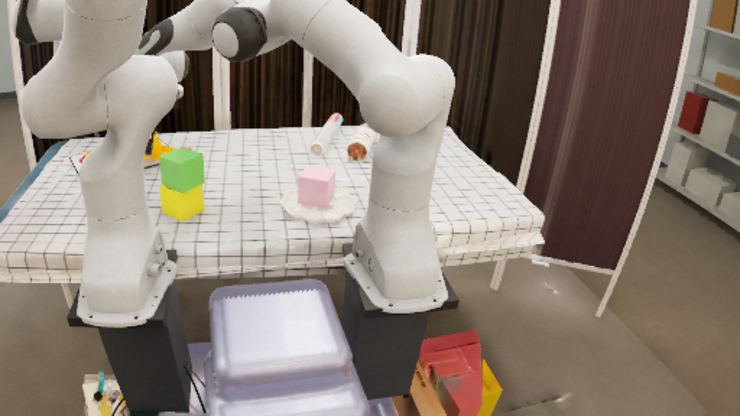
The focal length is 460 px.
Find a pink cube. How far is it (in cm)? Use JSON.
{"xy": [310, 194], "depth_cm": 103.7}
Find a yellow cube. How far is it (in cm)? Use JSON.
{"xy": [181, 207], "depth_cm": 95.6}
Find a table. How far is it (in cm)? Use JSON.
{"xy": [2, 217], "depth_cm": 91.2}
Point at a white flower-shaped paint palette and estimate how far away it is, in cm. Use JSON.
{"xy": [340, 208], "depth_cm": 106.1}
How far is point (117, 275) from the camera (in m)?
0.659
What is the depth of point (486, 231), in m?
1.056
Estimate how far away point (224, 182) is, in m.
1.161
